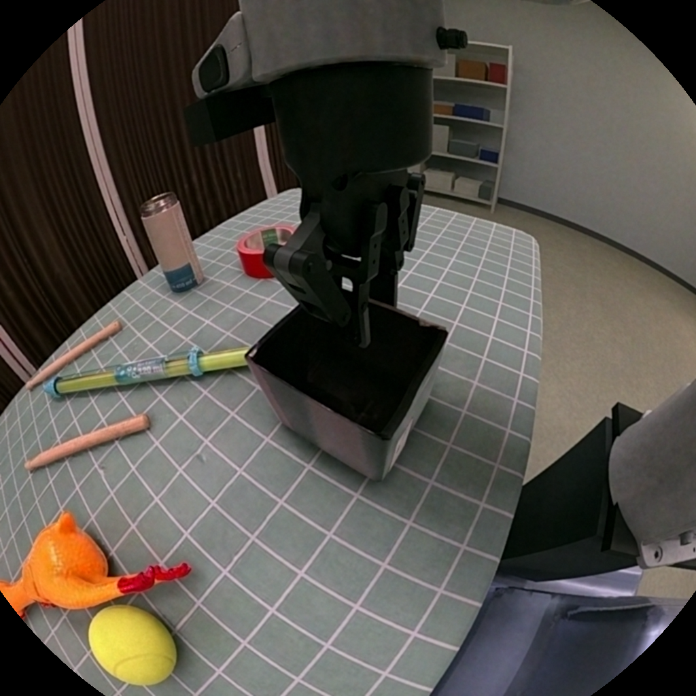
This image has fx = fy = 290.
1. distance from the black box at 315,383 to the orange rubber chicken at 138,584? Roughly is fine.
9 inches
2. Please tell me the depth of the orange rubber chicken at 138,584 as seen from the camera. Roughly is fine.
4 inches
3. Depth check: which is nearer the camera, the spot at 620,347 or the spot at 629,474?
The spot at 629,474
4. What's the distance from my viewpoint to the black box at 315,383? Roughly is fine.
11 inches
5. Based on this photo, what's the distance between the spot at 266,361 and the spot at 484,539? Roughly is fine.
9 inches
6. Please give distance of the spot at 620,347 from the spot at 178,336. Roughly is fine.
82 inches
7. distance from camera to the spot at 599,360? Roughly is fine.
47 inches
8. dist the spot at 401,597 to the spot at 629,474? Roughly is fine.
9 inches
